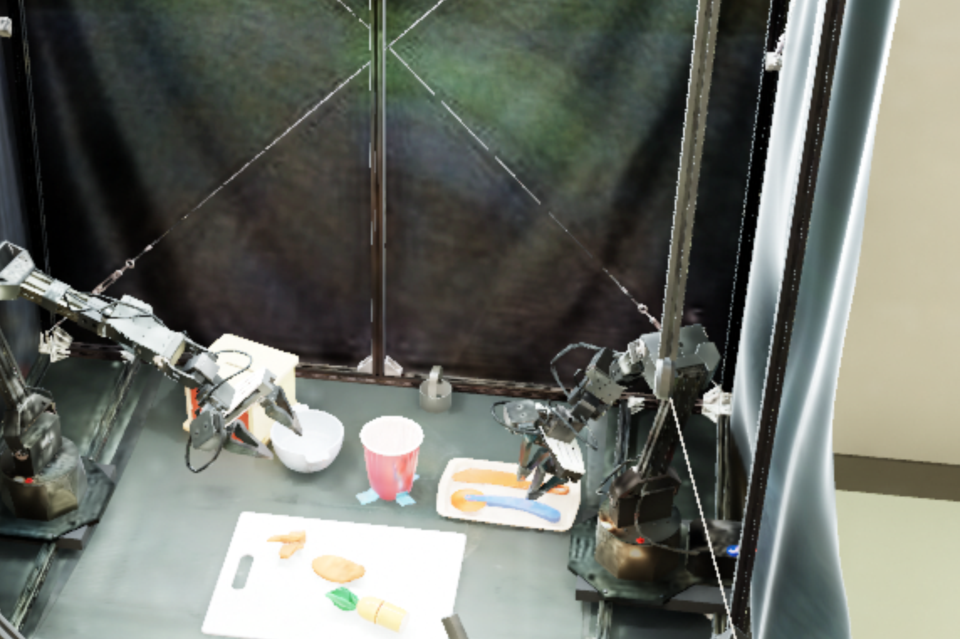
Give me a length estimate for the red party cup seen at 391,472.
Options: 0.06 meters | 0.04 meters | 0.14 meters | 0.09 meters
0.14 meters
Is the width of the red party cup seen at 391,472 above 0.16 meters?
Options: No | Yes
No
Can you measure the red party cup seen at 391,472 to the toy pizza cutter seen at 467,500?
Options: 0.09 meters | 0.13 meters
0.13 meters
